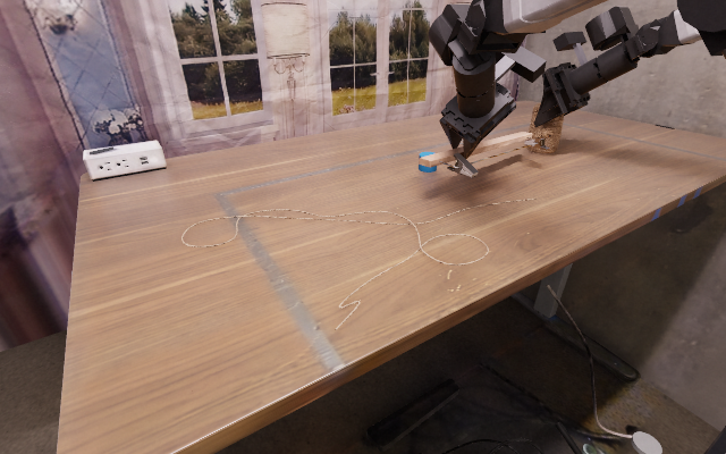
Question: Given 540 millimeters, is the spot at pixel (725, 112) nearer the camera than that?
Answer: No

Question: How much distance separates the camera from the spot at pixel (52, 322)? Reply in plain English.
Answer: In this image, the depth of the spot at pixel (52, 322) is roughly 907 millimeters.

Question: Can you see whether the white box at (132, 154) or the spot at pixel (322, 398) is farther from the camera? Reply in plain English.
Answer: Between the white box at (132, 154) and the spot at pixel (322, 398), the more distant from the lens is the spot at pixel (322, 398).

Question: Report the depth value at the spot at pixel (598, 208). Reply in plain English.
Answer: Seen from the camera, the spot at pixel (598, 208) lies at a depth of 645 millimeters.

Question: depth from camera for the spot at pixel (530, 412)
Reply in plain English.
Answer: The distance from the camera to the spot at pixel (530, 412) is 1252 millimeters.

